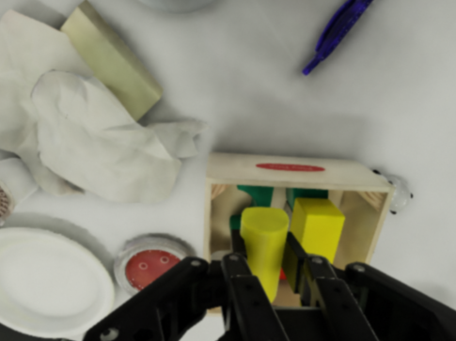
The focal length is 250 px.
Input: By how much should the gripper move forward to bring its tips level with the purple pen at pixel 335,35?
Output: About 3.7cm
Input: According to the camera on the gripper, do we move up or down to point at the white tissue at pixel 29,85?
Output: Up
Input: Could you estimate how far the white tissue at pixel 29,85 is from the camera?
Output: About 18.8cm
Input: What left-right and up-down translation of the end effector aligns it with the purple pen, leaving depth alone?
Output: Right 5.6cm / up 14.2cm
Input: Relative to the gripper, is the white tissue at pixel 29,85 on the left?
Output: Yes
